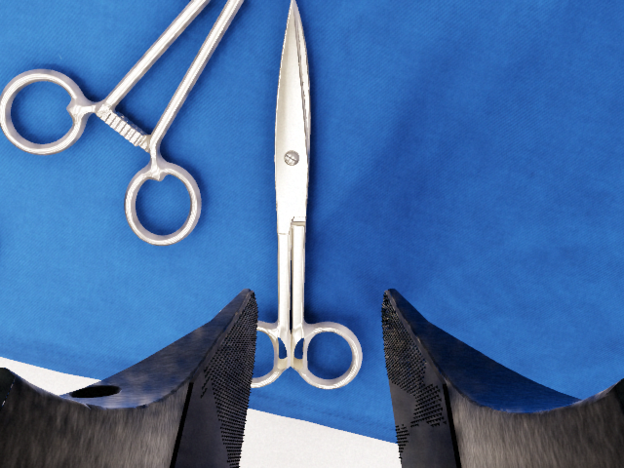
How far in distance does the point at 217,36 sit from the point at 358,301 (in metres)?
0.104

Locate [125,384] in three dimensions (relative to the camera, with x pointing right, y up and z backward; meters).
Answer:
(-0.029, -0.023, -0.081)

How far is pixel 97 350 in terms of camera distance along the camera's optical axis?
8.15 inches

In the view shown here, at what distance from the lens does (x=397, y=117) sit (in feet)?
0.556

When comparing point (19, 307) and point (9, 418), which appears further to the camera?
point (19, 307)

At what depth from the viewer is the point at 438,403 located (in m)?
0.088

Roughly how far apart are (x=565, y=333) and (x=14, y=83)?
210 millimetres

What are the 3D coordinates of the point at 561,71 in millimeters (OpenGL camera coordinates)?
(76, 50, -162)

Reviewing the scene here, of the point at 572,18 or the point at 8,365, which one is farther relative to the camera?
the point at 8,365

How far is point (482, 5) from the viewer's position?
0.511 feet

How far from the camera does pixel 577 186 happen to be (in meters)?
0.177

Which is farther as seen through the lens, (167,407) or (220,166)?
(220,166)

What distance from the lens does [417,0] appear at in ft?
0.511

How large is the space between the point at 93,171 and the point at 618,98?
173 millimetres

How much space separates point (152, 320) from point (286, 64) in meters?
0.110

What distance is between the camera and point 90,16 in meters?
0.161

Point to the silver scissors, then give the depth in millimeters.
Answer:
(288, 190), 173 millimeters

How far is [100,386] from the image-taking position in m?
0.080

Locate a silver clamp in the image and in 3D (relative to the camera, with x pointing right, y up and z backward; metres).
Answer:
(140, 138), at (-0.055, 0.031, -0.170)
